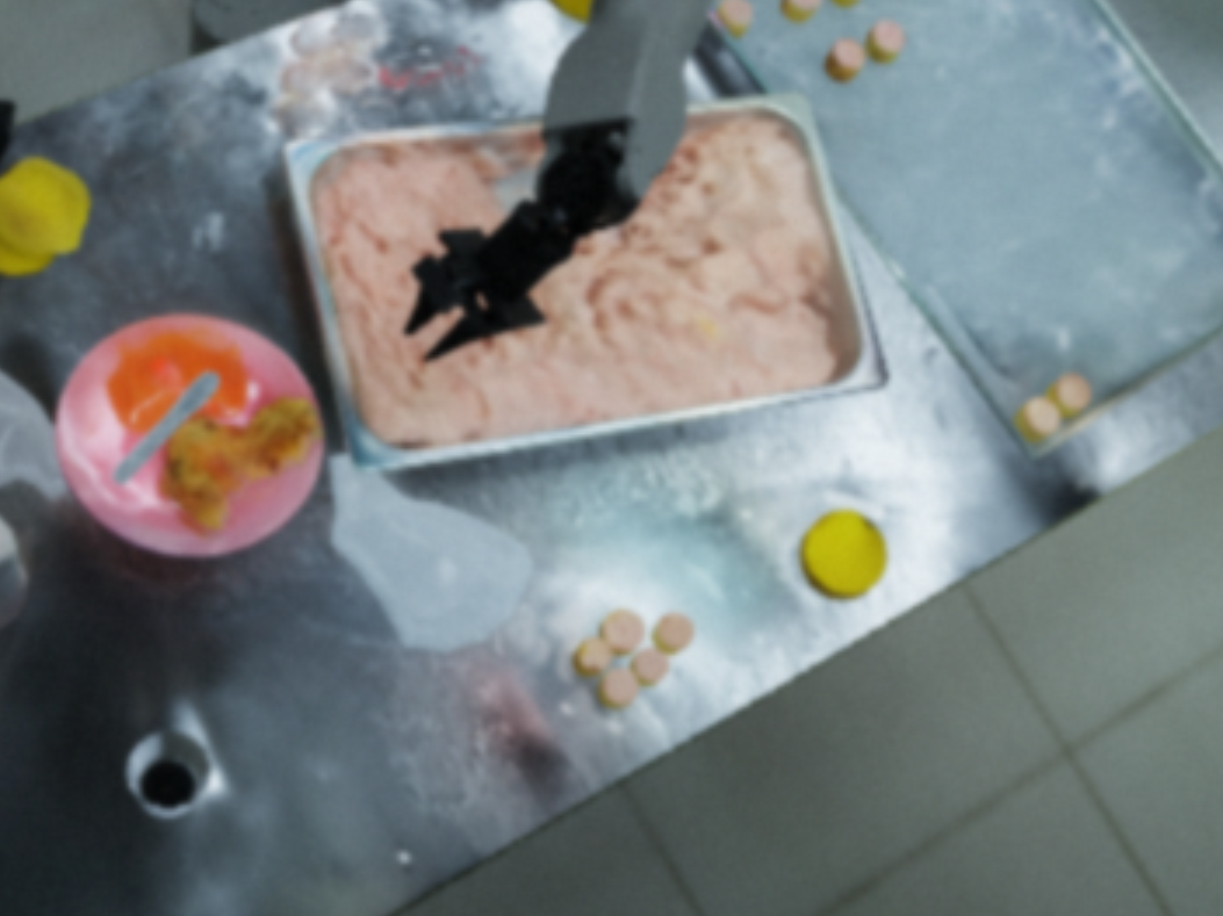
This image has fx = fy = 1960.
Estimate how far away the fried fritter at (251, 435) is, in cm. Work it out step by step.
True size ≈ 14.1 cm
Endpoints: (174, 497), (301, 397)
Size in the image = sqrt((301 - 174)^2 + (497 - 397)^2) = 162 px
Distance from the camera = focal length * true size / size in the image = 1960 * 14.1 / 162 = 170.6 cm
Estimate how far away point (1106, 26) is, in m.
2.208
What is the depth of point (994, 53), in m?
2.163
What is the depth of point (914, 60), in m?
2.127
